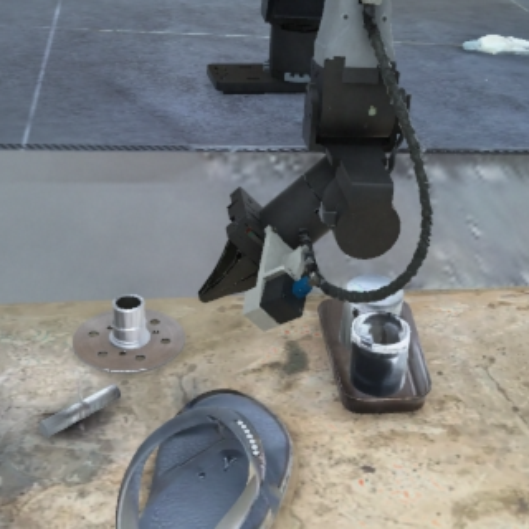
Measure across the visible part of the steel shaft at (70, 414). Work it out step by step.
True size: about 7.5 cm
Opposite edges: (40, 431), (119, 389)
Size in the image = sqrt((119 - 40)^2 + (431 - 389)^2) = 89 px
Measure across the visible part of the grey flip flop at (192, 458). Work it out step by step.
True size: about 13.3 cm
Opposite edges: (132, 458), (292, 458)
Size in the image = 292 - 132 = 160 px
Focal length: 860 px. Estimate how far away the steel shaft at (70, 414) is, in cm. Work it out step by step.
Depth = focal length * true size / size in the image = 860 * 7.5 / 89 = 72.5 cm
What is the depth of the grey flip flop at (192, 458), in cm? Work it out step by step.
Depth = focal length * true size / size in the image = 860 * 13.3 / 160 = 71.5 cm
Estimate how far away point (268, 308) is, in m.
0.726
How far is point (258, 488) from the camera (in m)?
0.630
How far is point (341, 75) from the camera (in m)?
0.722
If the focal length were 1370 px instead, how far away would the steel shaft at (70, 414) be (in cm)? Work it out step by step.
Depth = focal length * true size / size in the image = 1370 * 7.5 / 89 = 115.4 cm
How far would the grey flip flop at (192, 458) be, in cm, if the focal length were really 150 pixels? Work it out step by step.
Depth = focal length * true size / size in the image = 150 * 13.3 / 160 = 12.5 cm
